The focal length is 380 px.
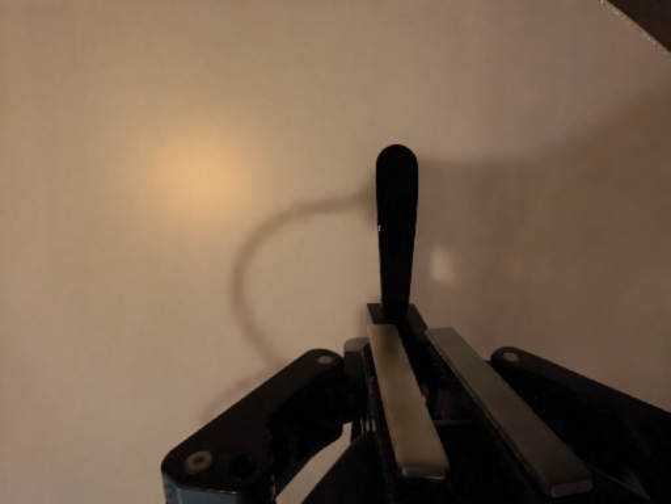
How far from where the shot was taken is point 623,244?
8.37 inches

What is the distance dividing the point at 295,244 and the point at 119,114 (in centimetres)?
11.4

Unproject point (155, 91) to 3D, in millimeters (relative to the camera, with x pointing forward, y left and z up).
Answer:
(196, 94, 83)

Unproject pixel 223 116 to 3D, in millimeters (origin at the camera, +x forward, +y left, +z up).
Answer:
(199, 59, 71)

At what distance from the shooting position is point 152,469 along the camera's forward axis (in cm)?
23.2

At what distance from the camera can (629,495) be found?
7.5 centimetres

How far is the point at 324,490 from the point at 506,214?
0.585ft

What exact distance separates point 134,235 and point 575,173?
0.24 metres

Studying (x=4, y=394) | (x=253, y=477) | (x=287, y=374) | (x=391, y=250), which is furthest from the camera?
(x=4, y=394)

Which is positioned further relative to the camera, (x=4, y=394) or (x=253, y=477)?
(x=4, y=394)

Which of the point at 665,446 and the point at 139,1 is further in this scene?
the point at 139,1

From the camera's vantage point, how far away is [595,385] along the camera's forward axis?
0.348 feet

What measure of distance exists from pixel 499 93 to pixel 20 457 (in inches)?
13.73

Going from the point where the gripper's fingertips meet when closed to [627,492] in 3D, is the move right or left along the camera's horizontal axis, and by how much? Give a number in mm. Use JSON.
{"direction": "right", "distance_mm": 34}

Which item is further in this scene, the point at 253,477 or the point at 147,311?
the point at 147,311

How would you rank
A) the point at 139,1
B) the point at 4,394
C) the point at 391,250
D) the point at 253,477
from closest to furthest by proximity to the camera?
the point at 253,477 < the point at 391,250 < the point at 139,1 < the point at 4,394

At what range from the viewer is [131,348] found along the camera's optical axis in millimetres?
219

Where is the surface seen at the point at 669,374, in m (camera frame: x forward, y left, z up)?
(0.226, -0.200, -0.073)

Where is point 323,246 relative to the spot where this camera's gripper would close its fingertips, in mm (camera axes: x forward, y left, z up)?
(40, 31, 36)

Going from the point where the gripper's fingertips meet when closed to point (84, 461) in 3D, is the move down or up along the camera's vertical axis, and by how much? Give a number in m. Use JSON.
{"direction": "down", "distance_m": 0.095}

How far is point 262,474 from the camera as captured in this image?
0.249 ft

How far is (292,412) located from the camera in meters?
0.10

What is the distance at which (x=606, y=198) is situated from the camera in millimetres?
208

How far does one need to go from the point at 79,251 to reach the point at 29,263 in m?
0.03

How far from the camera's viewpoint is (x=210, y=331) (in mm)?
218

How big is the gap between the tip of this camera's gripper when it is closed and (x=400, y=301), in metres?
0.02
